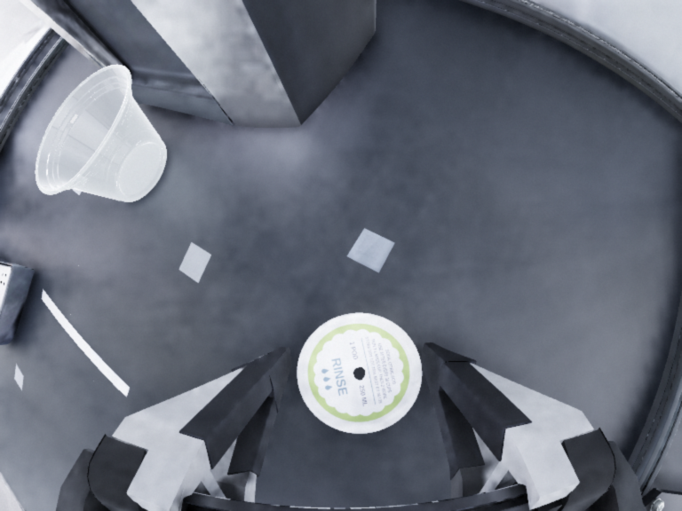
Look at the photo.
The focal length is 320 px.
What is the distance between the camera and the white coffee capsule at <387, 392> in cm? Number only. 11.8
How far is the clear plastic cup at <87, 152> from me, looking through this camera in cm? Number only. 18.1
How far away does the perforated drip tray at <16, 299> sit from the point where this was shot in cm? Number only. 19.0
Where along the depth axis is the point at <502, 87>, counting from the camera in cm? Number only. 18.7
